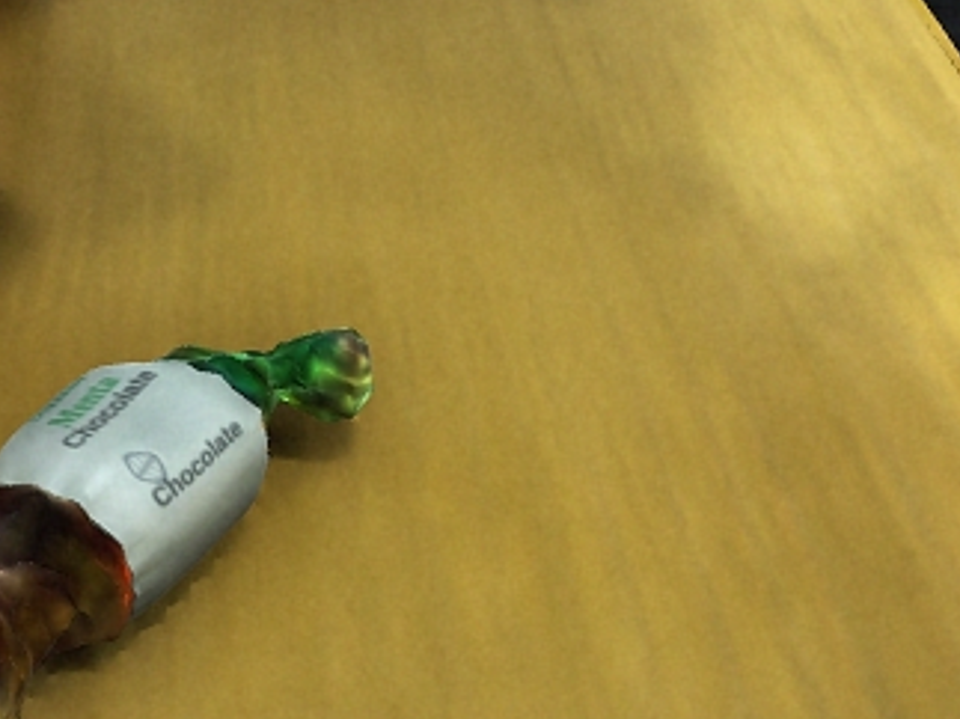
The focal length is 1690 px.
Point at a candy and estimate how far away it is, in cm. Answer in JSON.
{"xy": [84, 462], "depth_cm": 14.8}
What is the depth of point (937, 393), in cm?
20.5
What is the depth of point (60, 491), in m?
0.146
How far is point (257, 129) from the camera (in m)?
0.228
